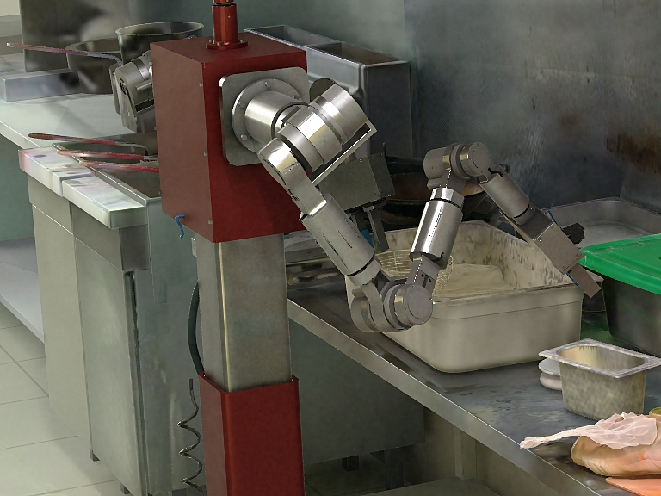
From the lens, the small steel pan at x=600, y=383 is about 3.26 meters away.
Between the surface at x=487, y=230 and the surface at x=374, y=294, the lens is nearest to the surface at x=374, y=294.
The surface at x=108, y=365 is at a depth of 5.04 meters.
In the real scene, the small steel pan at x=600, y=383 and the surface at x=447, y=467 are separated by 1.94 meters, point to point.
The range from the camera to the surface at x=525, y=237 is 3.31 meters.
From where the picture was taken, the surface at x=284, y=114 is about 3.10 meters away.
